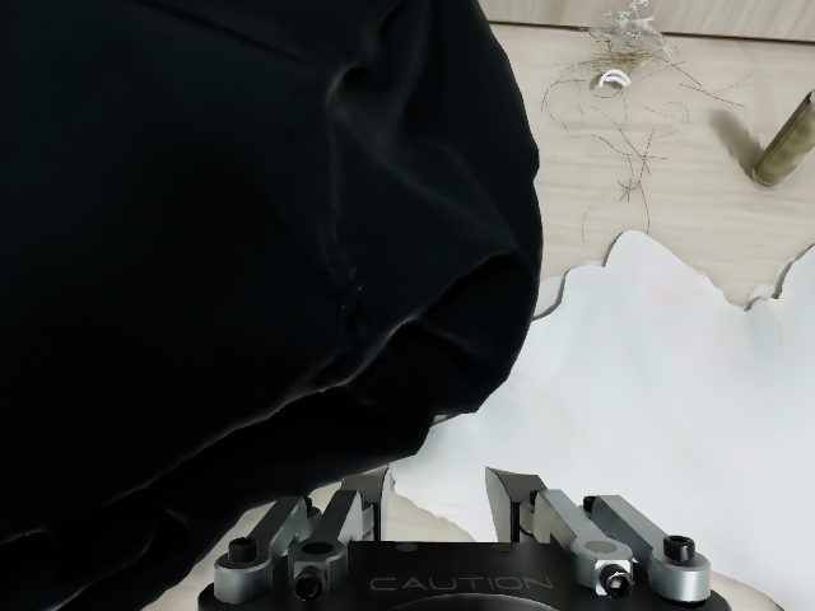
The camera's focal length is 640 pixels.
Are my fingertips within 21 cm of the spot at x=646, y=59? No
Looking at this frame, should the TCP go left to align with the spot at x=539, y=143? No
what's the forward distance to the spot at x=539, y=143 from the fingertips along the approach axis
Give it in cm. About 13.9 cm
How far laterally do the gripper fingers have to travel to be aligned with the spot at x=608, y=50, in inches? 4.4 in to the right
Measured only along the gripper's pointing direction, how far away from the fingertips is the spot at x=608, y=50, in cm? About 17.0 cm
